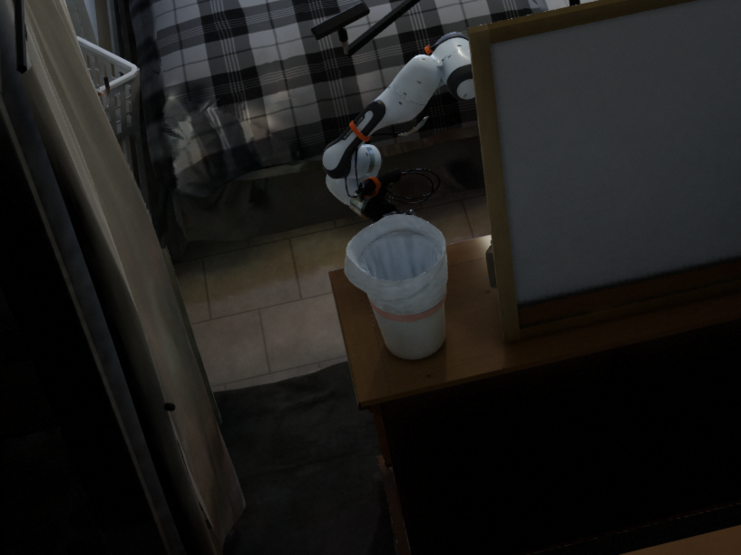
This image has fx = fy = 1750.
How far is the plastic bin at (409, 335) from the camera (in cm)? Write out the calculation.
Physical size: about 17.8 cm
Opposite edges: (379, 326), (445, 333)
Size in the image = sqrt((445 - 379)^2 + (333 - 326)^2) = 66 px
Distance = focal length * physical size / size in the image = 1750 * 17.8 / 66 = 472.0 cm
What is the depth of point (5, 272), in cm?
382.1
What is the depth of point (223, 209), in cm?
595.3
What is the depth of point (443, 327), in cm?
445.4
